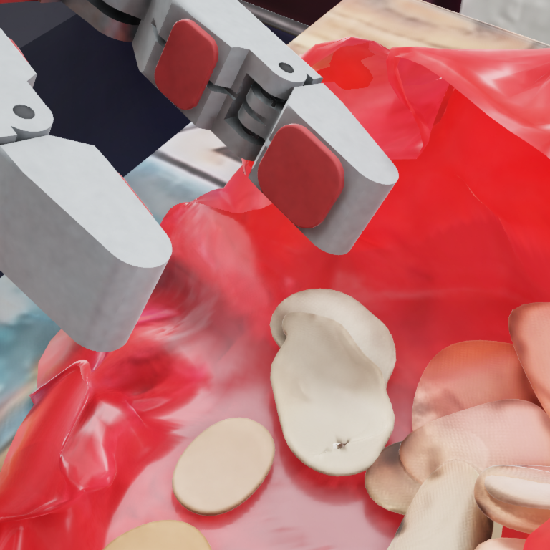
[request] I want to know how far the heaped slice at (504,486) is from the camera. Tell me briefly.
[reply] I'd say 27.4 centimeters.
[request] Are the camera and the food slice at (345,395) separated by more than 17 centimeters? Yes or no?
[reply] yes
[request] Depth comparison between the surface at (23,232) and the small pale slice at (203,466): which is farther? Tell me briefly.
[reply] The small pale slice at (203,466), by depth.
